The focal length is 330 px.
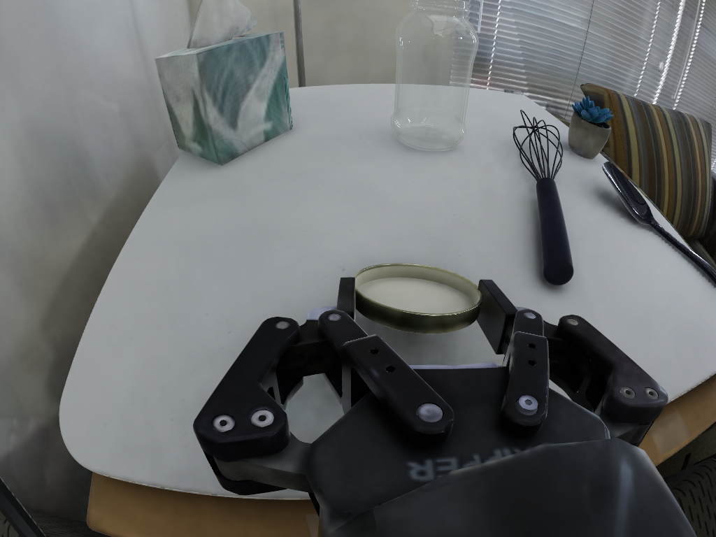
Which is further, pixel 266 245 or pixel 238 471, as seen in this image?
pixel 266 245

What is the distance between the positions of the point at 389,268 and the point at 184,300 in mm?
140

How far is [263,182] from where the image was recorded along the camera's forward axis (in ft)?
0.994

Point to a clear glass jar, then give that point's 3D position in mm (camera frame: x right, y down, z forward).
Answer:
(435,110), at (80, -162, 304)

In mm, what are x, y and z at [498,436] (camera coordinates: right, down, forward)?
(34, 41, 68)

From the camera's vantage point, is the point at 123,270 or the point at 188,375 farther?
the point at 123,270

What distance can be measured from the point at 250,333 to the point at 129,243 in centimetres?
16.3

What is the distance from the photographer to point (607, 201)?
295mm

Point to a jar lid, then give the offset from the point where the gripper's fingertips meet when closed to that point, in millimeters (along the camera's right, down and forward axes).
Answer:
[437, 291], offset (13, 1, 8)

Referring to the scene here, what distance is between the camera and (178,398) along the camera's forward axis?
0.513 ft

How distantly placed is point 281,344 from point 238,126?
0.993 feet

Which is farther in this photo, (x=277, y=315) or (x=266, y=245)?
(x=266, y=245)

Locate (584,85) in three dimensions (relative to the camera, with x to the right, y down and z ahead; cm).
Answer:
(52.3, -42.3, 55.5)

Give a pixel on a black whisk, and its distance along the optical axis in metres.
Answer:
(561, 255), 0.200 metres

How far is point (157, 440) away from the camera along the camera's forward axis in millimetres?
138

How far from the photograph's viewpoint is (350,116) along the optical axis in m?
0.419

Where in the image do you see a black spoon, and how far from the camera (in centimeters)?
(643, 208), 27.8 centimeters

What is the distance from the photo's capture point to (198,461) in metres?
0.133

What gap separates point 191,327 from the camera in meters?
0.190

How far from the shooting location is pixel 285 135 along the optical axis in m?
0.379

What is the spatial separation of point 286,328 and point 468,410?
6.5 cm

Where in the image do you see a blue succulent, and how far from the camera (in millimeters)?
(581,129), 341 millimeters
